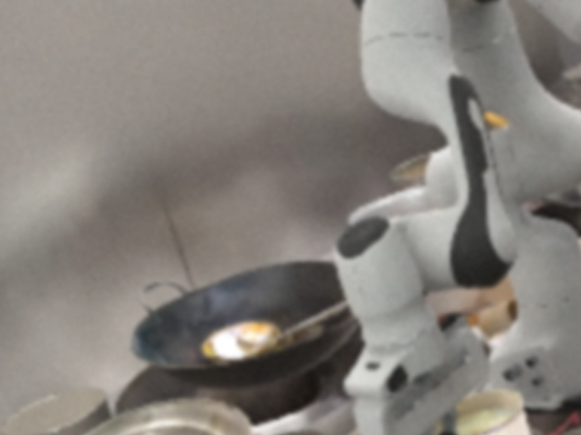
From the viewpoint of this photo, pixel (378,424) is 2.00 metres away.
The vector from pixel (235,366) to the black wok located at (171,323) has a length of 0.36 metres.
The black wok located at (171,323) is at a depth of 3.28 metres.
